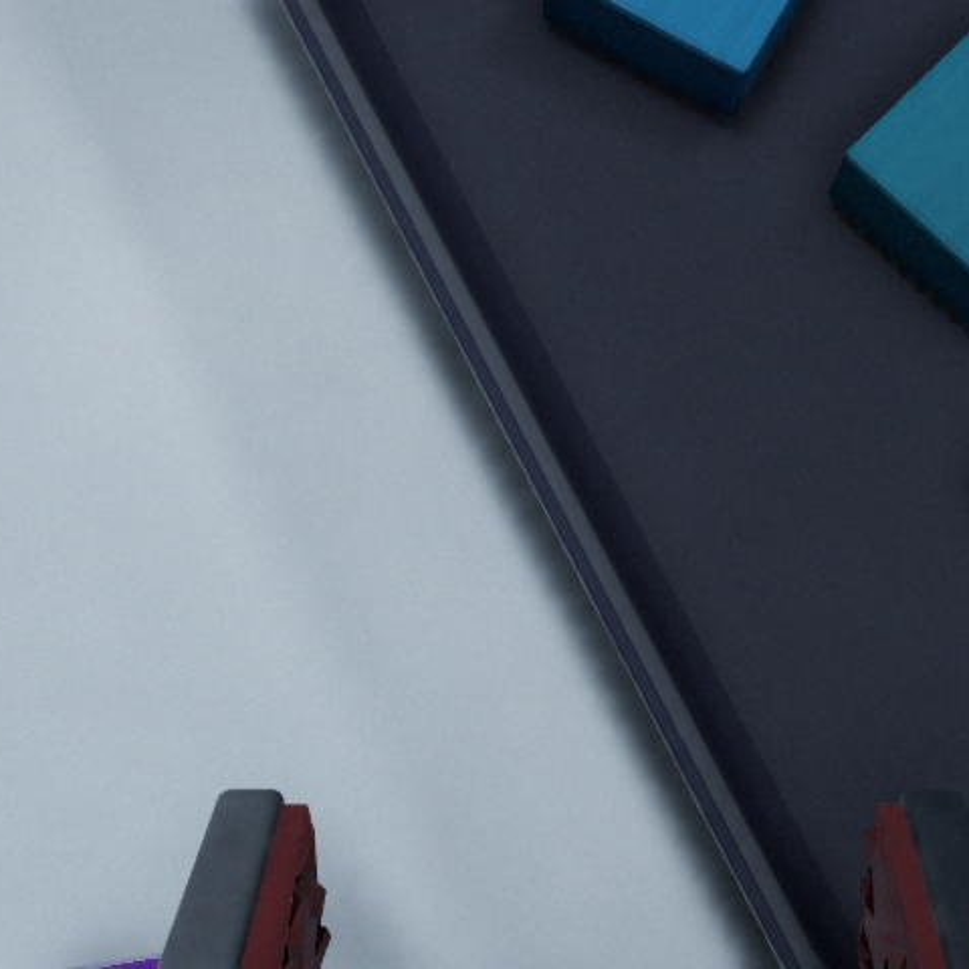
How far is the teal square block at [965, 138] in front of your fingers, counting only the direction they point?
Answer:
89 mm
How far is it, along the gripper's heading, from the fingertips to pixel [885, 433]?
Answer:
78 mm
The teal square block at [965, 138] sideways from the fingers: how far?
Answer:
47 mm right
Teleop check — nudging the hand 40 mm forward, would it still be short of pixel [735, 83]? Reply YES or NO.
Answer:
YES
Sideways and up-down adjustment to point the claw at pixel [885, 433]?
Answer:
38 mm right, 3 mm up
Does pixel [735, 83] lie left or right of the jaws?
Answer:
Right
